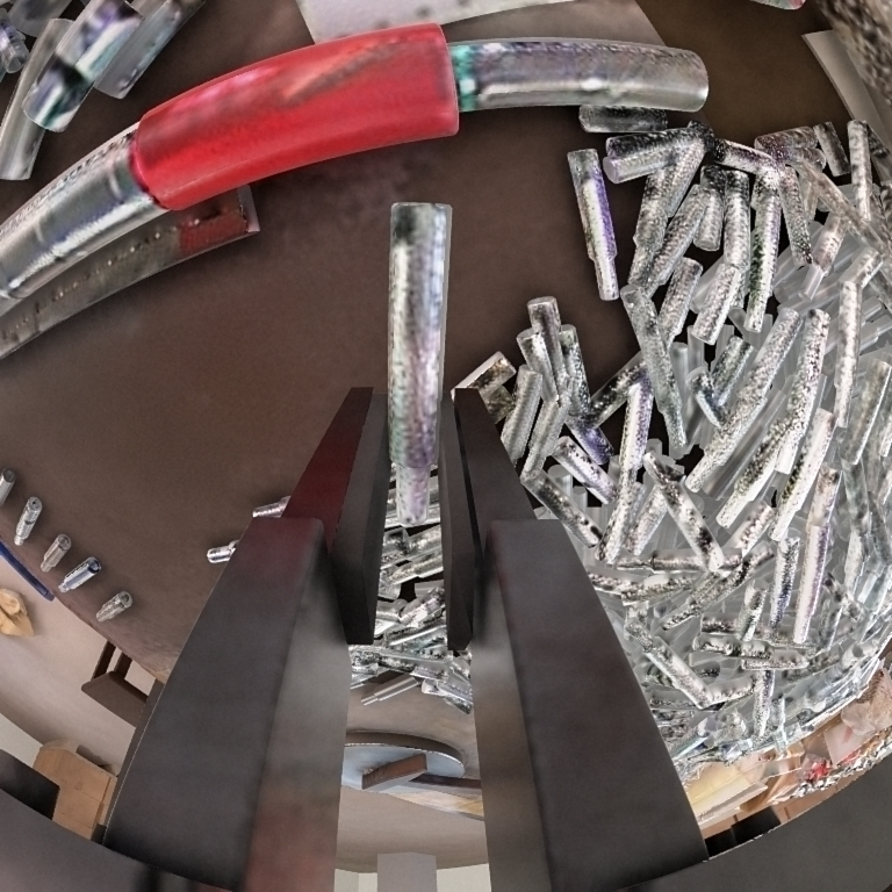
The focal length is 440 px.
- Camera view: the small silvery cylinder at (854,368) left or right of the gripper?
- Right
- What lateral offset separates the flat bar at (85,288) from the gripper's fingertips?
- Left by 11.3 centimeters
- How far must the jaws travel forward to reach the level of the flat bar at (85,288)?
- 5.1 centimeters
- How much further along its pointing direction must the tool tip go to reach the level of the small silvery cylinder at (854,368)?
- 2.1 centimeters
